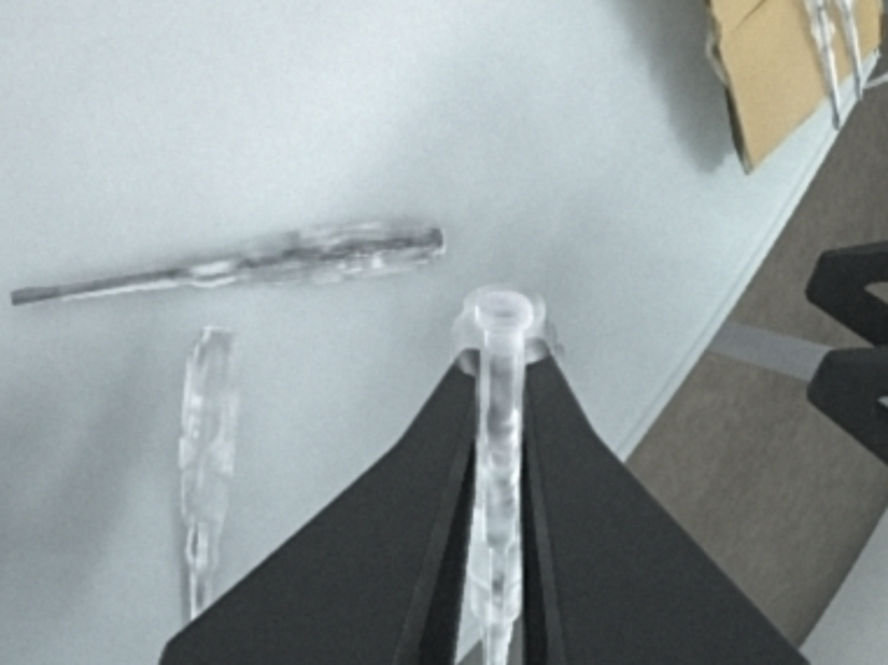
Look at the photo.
| the clear screwdriver seen at (343,255) lateral side vs the fingertips | Left |
| forward gap from fingertips along the tool axis to the clear screwdriver seen at (343,255) | 0.086 m |
